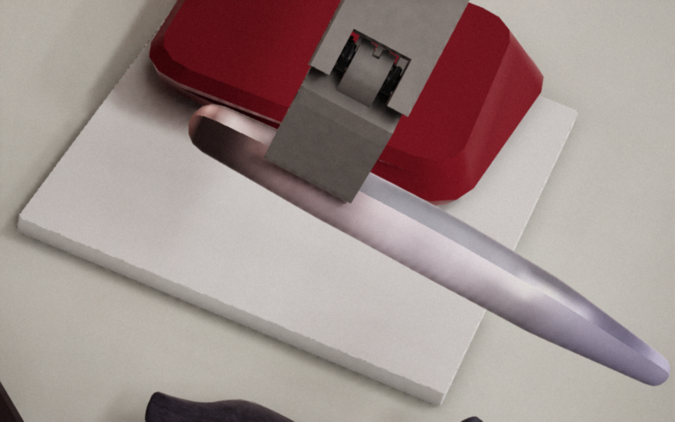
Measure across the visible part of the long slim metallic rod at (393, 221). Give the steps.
Real span: about 19.2 cm
Edge pixels: (193, 112), (669, 371)
Span in the image = sqrt((669 - 193)^2 + (371 - 112)^2) = 542 px
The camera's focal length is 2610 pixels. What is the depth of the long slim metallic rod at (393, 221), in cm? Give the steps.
Distance = focal length * real span / span in the image = 2610 * 19.2 / 542 = 92.5 cm
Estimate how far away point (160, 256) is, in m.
1.11
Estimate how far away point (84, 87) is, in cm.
119.7
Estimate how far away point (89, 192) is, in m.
1.13
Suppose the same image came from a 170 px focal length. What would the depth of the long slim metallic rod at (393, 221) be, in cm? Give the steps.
Distance = focal length * real span / span in the image = 170 * 19.2 / 542 = 6.0 cm
